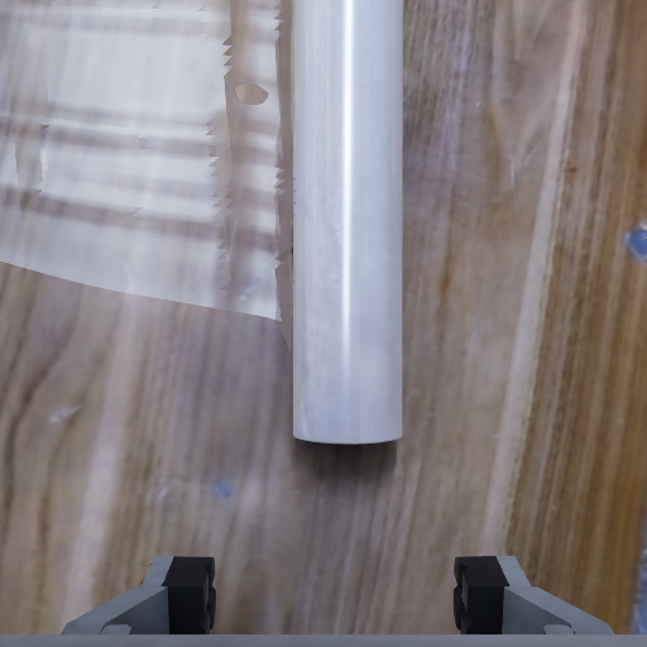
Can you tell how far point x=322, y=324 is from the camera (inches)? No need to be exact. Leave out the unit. 11
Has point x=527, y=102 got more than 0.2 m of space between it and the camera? yep
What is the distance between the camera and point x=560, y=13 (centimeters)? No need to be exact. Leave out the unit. 34
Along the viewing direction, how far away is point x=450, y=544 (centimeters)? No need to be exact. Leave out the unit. 34
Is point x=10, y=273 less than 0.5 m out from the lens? yep
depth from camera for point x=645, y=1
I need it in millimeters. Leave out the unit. 348
